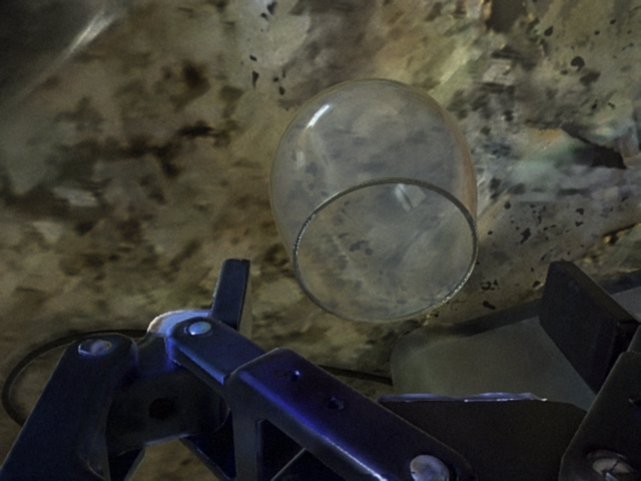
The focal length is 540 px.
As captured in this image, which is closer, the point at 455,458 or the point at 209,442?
the point at 455,458

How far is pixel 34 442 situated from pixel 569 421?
8.5 cm

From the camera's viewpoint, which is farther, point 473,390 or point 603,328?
point 473,390

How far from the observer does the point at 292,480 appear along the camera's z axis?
0.078 metres

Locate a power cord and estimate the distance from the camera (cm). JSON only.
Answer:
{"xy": [28, 360], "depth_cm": 34.3}

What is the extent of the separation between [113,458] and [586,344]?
0.372 ft

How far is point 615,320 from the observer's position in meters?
0.124

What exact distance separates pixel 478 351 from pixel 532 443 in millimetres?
231

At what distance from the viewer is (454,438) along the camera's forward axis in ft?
0.284

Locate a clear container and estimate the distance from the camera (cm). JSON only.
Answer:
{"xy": [370, 243], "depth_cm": 26.5}

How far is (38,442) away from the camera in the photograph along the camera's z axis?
8.0 cm

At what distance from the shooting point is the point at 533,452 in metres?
0.084

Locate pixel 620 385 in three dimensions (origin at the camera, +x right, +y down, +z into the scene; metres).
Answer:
(0.050, 0.024, 0.090)

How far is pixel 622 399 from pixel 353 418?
0.044m

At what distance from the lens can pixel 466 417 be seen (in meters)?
0.092

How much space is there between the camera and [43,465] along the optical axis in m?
0.076

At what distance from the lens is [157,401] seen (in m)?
0.106

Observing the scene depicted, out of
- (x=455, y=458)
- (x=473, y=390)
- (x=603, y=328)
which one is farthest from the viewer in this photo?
(x=473, y=390)

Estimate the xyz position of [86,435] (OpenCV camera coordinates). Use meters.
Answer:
(-0.036, 0.030, 0.082)
